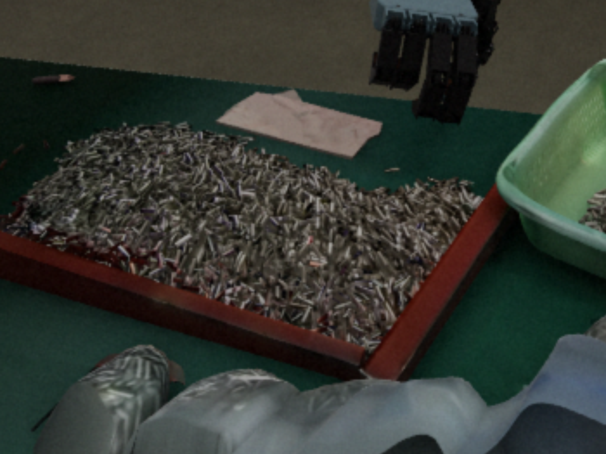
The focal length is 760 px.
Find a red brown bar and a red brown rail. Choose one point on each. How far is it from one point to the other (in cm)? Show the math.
Red brown bar: at (478, 248), depth ≈ 73.4 cm
Red brown rail: at (179, 304), depth ≈ 69.0 cm
Offset across the image ≈ 28.6 cm
Depth offset = 73.4 - 69.0 = 4.4 cm
Straight-line distance = √(offset across the image² + depth offset²) = √(28.6² + 4.4²) = 28.9 cm
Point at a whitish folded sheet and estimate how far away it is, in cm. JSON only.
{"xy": [319, 136], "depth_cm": 94.5}
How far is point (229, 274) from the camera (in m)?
0.720
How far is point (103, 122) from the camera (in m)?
1.007
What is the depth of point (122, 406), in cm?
59.6
